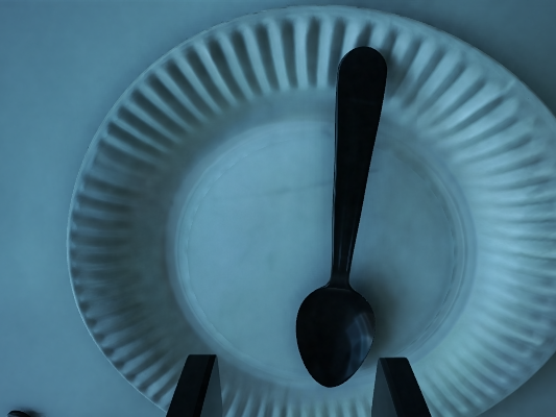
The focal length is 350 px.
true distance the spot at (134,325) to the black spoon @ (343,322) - 10.4 cm
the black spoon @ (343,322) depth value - 17.4 cm
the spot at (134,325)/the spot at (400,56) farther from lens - the spot at (134,325)
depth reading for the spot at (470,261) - 16.2 cm
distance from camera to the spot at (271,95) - 13.9 cm
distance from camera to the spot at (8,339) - 20.5 cm
